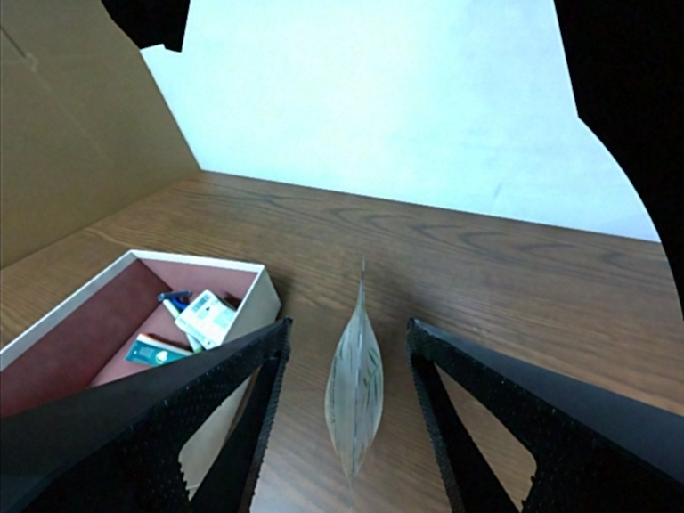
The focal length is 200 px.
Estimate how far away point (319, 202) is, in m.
0.519
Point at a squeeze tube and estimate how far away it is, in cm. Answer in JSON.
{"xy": [355, 411], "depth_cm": 5.1}
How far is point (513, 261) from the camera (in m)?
0.367
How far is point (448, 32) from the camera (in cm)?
30.7
